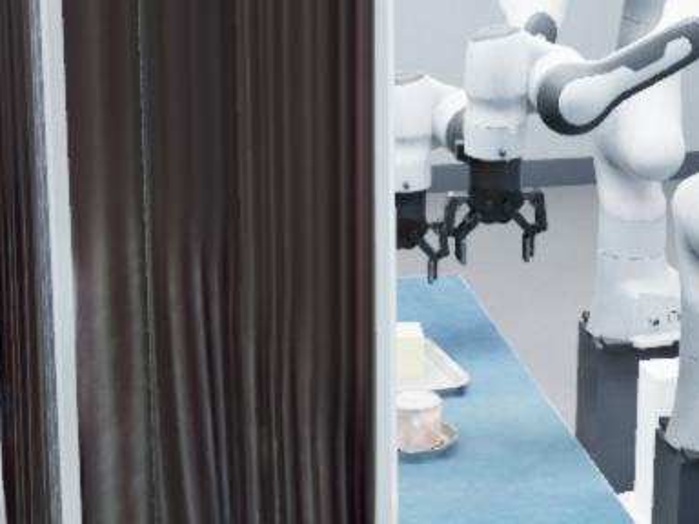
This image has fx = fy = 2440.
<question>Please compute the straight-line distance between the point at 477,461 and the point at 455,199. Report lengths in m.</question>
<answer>approx. 0.40 metres</answer>
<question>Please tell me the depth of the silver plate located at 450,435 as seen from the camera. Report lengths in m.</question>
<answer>approx. 3.62 metres</answer>
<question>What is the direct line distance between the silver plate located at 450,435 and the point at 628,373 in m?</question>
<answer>approx. 0.52 metres</answer>
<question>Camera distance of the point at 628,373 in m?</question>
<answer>approx. 4.03 metres</answer>
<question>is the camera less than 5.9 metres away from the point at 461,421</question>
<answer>yes</answer>
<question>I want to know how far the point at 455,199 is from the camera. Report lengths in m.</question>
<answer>approx. 3.43 metres</answer>
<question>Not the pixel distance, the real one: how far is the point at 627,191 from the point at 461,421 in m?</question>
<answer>approx. 0.55 metres</answer>
